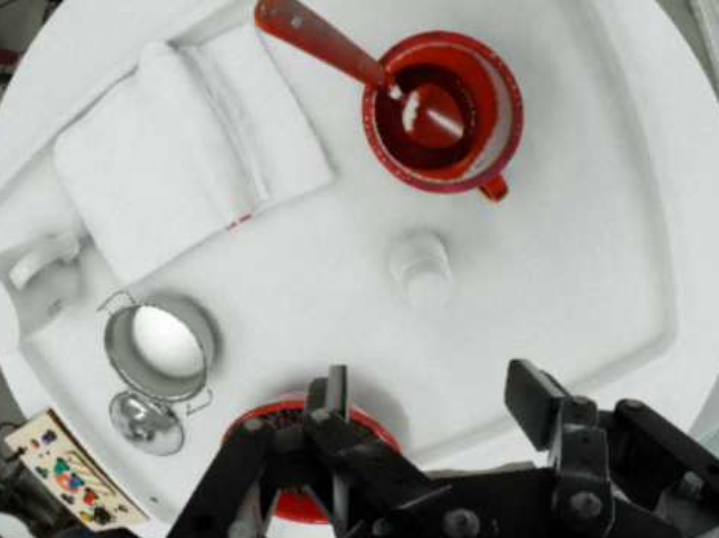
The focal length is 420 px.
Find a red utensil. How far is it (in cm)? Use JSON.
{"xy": [275, 16], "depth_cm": 13.5}
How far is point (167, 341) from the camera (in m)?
0.363
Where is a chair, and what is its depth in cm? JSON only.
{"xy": [8, 517], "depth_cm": 115.0}
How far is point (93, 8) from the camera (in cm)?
27.1
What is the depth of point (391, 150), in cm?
29.0
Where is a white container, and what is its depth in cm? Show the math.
Location: (429, 261)
Opposite edges: (395, 280), (447, 262)
Size in pixels = sqrt((447 - 395)^2 + (280 - 262)^2) = 55 px
Physical size: about 3.6 cm
Depth = focal length * physical size / size in pixels = 420 * 3.6 / 55 = 27.5 cm
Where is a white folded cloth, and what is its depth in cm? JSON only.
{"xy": [162, 202], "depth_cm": 30.1}
